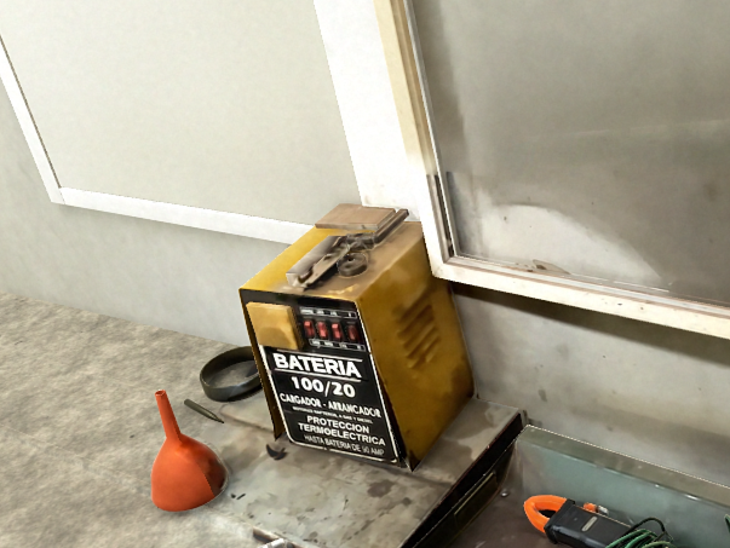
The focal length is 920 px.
Q: depth from camera for the orange funnel near (188, 468)
In m, please.
A: 1.26 m
Q: Given the surface at (195, 171) and the surface at (224, 476), return the one farther from the camera.
A: the surface at (195, 171)
Q: Given the dark ring near (242, 393) and the yellow battery charger near (348, 356), return the one farther from the camera.
A: the dark ring
Q: From the camera, how far is the surface at (41, 119)? In m, please.
A: 1.89 m
Q: Guess how far the surface at (67, 70) is from the lens. In m, please.
A: 1.74 m
Q: Work out whether the surface at (40, 53) or the surface at (190, 22) is the more distant one.
A: the surface at (40, 53)
Q: From the surface at (308, 159), how far is the orange funnel near (188, 468)? In m, please.
A: 0.49 m
Q: How far is the surface at (308, 159) from me, looking through this camera? In m, please.
A: 1.40 m
